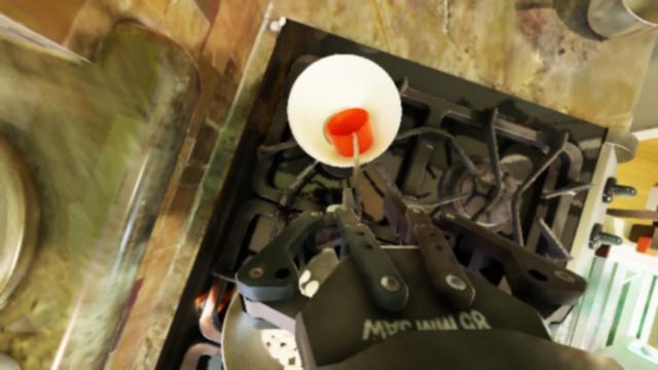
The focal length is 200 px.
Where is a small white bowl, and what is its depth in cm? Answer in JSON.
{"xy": [313, 113], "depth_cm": 24.5}
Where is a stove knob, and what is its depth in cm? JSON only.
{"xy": [613, 190], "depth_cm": 32.3}
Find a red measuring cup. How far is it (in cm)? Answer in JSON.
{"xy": [358, 139], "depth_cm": 21.4}
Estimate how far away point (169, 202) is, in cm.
27.1
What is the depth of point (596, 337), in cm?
37.0
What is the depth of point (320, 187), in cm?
31.7
